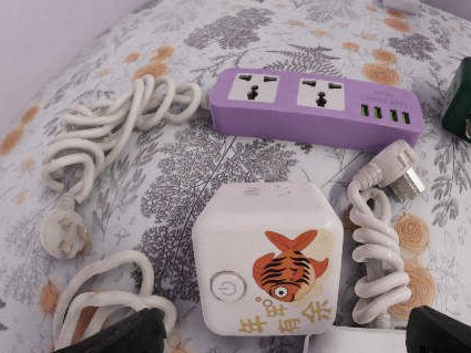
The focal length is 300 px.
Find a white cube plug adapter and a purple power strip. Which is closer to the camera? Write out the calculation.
White cube plug adapter: at (286, 248), depth ≈ 10.7 cm
Purple power strip: at (340, 121), depth ≈ 19.3 cm
Comparison: 10.7 < 19.3
Closer to the camera: white cube plug adapter
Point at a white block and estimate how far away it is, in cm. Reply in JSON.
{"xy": [405, 6], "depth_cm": 33.4}
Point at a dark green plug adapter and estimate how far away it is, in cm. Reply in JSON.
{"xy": [469, 102], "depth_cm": 19.1}
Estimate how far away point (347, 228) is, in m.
0.19
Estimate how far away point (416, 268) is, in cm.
17.4
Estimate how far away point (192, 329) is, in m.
0.16
